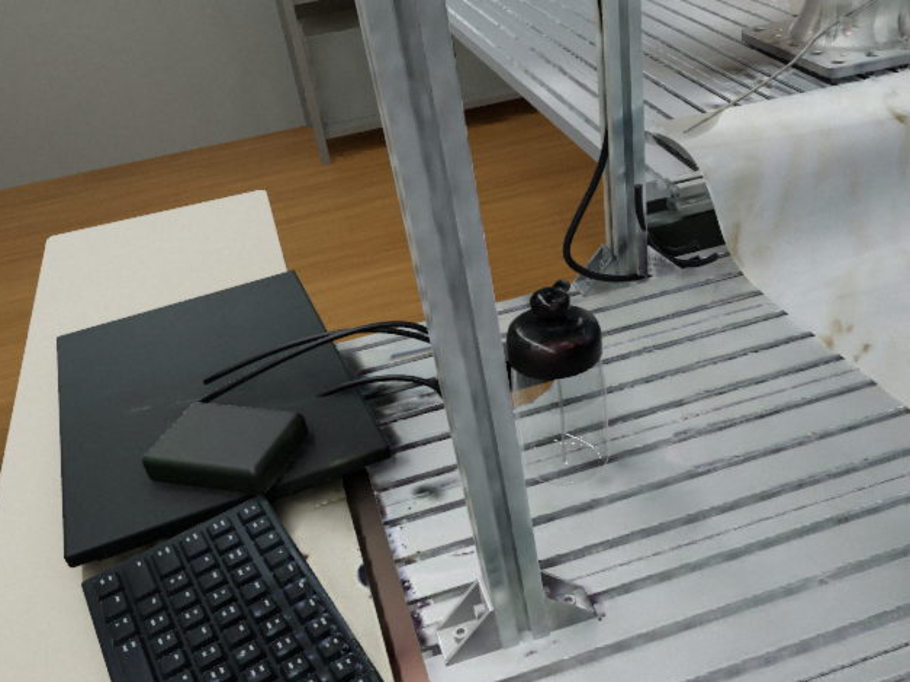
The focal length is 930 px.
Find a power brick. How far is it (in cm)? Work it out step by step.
Position in the image: (208, 459)
Edges: (157, 441), (294, 455)
Span in pixels = √((294 − 157)² + (455 − 441)²) = 138 px
Real span ≈ 10.3 cm
Distance from the camera = focal length × real span ÷ span in pixels = 930 × 10.3 ÷ 138 = 69.4 cm
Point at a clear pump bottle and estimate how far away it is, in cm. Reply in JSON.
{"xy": [575, 452], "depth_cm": 62.7}
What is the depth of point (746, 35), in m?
1.191
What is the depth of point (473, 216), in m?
0.388
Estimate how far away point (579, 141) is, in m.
1.045
